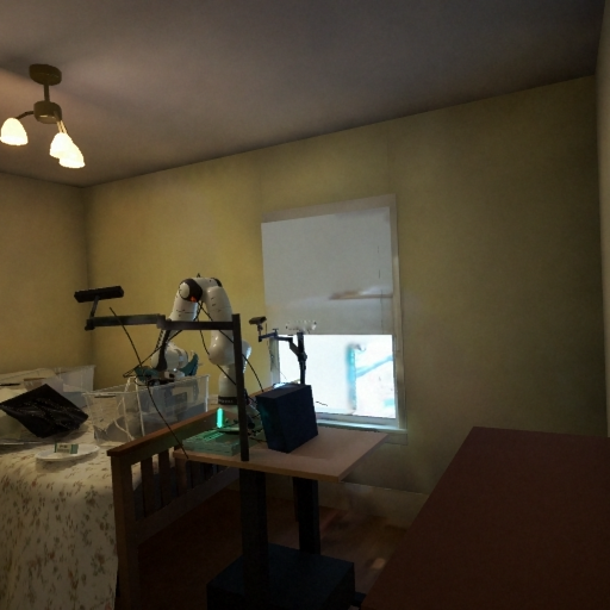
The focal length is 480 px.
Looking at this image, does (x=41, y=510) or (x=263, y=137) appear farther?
(x=263, y=137)

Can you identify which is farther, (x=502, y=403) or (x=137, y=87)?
(x=502, y=403)

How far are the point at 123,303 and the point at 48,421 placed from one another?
6.012 ft

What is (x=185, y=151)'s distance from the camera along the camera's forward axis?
3.406 meters

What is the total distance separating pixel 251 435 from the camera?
2057mm

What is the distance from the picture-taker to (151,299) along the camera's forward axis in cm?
397.7

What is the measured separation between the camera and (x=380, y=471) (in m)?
3.096

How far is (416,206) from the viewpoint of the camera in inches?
114.84

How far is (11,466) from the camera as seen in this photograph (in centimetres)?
207.8

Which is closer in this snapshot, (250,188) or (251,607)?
(251,607)

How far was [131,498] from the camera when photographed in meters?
1.796

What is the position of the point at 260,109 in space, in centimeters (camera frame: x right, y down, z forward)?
(-24.9, -109.1, 269.5)

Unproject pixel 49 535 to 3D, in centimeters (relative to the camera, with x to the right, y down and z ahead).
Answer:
(-98.8, 89.1, 187.1)

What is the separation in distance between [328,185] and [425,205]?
670 mm

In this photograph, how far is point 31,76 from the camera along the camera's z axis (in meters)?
2.105

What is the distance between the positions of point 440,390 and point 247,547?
1.525 meters

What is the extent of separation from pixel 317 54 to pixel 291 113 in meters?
0.691
